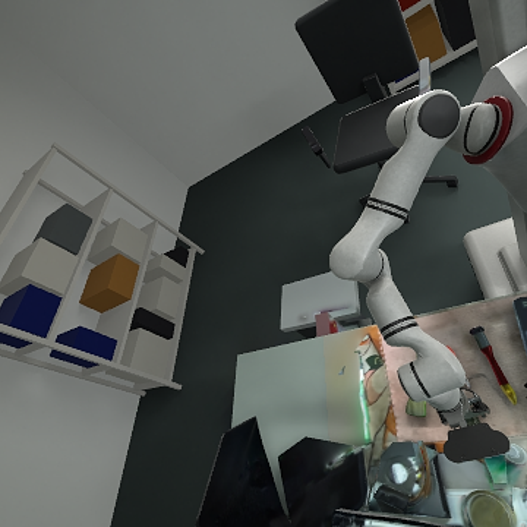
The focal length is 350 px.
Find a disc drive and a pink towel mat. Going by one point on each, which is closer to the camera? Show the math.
Disc drive: pixel (419, 495), depth ≈ 72.2 cm
Pink towel mat: pixel (441, 325), depth ≈ 87.9 cm
Comparison: 72.2 < 87.9
Closer to the camera: disc drive
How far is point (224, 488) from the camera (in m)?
0.830
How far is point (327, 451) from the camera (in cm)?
87.7
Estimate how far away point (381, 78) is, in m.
1.814
